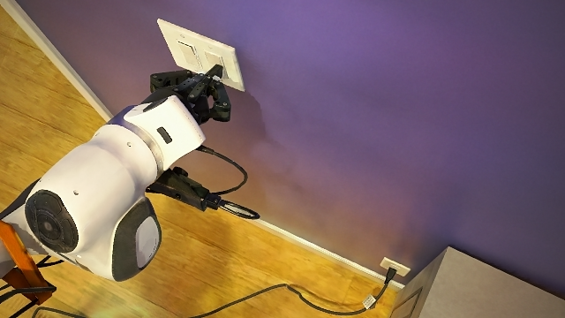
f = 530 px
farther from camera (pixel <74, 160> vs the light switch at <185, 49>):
The light switch at <185, 49>
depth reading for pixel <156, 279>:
1.866m
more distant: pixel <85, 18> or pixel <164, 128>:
Pixel <85, 18>
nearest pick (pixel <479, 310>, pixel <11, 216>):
Pixel <11, 216>
